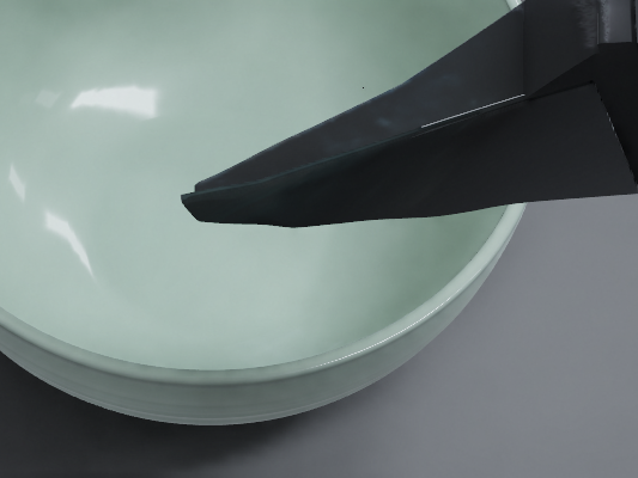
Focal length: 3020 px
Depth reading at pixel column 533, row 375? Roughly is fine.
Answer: 25 inches
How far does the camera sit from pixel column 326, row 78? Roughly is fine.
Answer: 26 inches
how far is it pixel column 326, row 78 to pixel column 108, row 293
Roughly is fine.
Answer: 3 inches
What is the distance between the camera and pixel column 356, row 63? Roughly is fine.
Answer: 26 inches
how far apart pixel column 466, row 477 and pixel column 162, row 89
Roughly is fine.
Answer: 4 inches
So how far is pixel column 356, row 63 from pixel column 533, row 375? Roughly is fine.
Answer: 3 inches
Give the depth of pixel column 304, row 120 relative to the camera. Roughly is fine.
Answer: 26 inches
